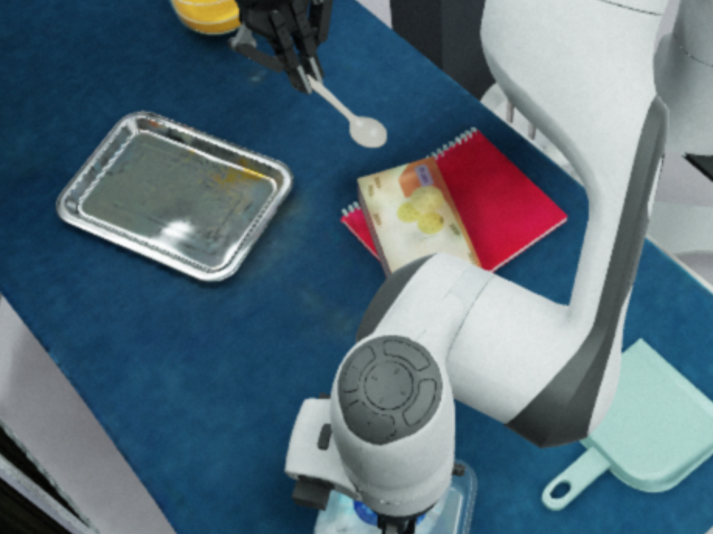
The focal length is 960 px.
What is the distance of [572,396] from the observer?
2.095ft

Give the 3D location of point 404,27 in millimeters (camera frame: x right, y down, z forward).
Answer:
(80, -397, 1593)

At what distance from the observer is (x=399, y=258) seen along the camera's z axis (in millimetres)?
1044

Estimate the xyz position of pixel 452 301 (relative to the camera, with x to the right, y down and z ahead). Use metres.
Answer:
(0.067, 0.024, 0.668)

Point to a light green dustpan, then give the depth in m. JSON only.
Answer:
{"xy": [664, 423], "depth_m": 0.963}

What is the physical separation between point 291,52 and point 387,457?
0.536 m

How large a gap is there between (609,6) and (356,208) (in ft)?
1.991

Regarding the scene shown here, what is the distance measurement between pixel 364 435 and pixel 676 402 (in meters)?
0.485

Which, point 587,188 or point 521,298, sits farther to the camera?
point 521,298

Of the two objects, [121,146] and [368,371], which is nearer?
[368,371]

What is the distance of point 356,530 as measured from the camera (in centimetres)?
89.7

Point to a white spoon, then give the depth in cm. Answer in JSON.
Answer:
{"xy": [370, 129], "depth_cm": 102.6}

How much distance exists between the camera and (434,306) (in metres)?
0.663

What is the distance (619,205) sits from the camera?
0.606 meters

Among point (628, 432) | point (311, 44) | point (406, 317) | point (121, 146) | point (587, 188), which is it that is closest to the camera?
point (587, 188)

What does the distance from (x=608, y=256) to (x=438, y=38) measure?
958mm

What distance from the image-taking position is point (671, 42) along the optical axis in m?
1.077

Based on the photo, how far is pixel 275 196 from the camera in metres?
1.158

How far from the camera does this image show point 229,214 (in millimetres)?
1165

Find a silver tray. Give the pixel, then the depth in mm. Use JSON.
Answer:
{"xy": [204, 219], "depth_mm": 1166}
